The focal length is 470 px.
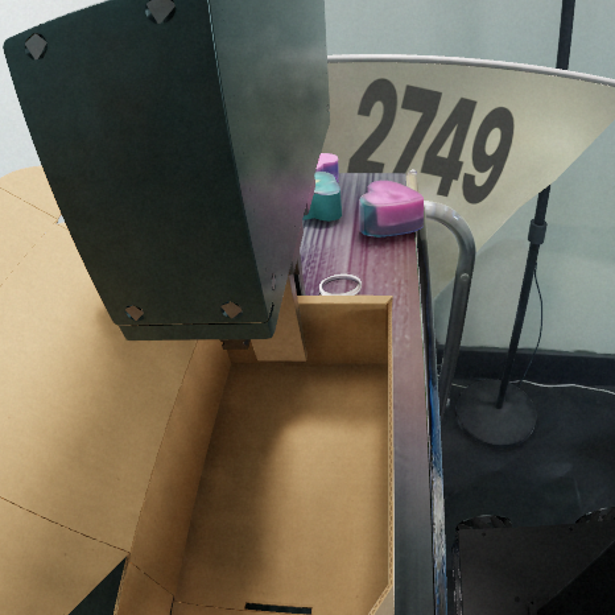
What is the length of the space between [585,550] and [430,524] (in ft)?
3.285

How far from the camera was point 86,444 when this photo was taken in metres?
0.143

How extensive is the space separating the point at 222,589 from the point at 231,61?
0.167 meters

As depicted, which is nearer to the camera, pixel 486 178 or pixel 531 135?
pixel 531 135

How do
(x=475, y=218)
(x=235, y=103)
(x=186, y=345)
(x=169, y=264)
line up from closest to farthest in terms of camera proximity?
(x=235, y=103) → (x=169, y=264) → (x=186, y=345) → (x=475, y=218)

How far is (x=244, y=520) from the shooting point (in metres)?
0.174

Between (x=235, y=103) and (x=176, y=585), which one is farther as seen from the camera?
(x=176, y=585)

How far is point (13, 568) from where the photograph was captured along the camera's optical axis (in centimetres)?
10.4

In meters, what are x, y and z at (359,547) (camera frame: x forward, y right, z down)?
(0.160, 0.018, 0.090)

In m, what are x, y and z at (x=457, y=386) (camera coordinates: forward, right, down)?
(1.589, 0.530, 0.276)

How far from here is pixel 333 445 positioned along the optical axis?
0.648 feet

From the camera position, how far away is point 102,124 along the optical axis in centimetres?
8.1

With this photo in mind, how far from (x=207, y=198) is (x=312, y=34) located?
0.108 metres

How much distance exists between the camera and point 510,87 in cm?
42.9

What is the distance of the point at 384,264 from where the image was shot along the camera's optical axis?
30.1 cm

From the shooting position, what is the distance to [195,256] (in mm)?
101

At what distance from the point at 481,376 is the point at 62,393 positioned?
163.0 cm
